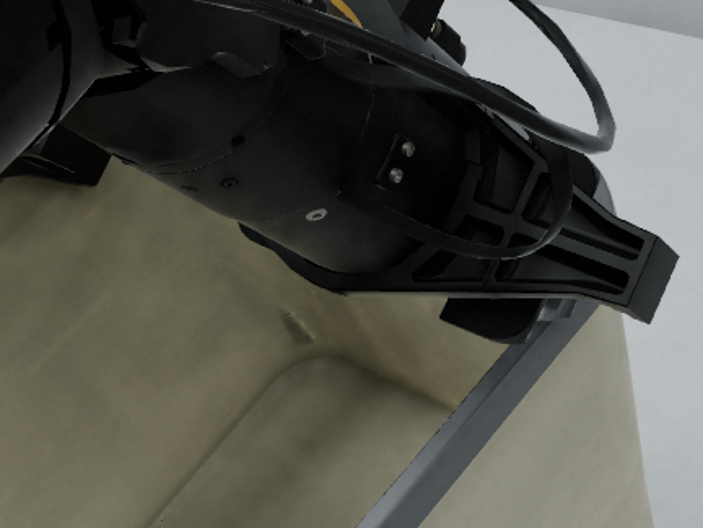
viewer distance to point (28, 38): 23.0 cm
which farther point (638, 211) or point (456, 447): point (638, 211)
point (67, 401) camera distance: 65.6 cm
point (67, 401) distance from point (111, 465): 4.5 cm
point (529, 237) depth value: 37.1 cm
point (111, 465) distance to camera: 68.4 cm
